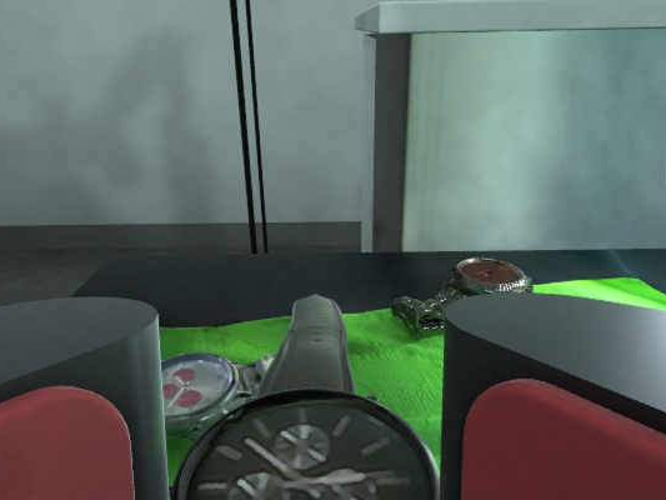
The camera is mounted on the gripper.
The range from the camera to pixel <395, 83> is 36.2 cm.
Seen from the camera, pixel <81, 309> lies at a depth of 6.5 cm.
The range from the camera to pixel <293, 471> is 8.0 cm.
